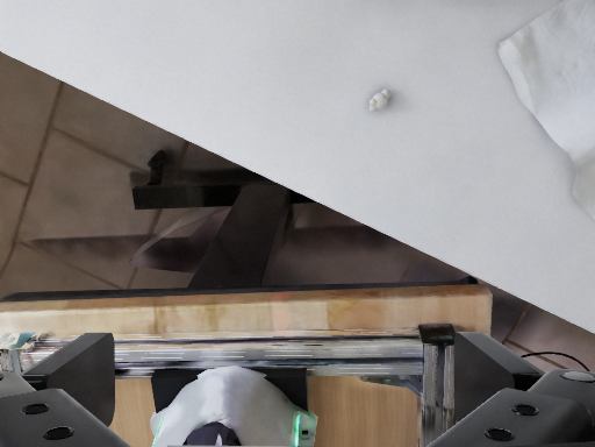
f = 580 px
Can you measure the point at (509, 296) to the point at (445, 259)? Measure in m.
Approx. 0.91 metres.

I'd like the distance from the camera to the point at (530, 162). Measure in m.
Approx. 0.58 metres.

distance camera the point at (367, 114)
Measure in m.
Approx. 0.57 metres.

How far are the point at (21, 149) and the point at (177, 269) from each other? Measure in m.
Approx. 0.48 metres.

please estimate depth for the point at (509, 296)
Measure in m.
Approx. 1.44 metres.

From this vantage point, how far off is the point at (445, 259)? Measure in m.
Approx. 0.62 metres.

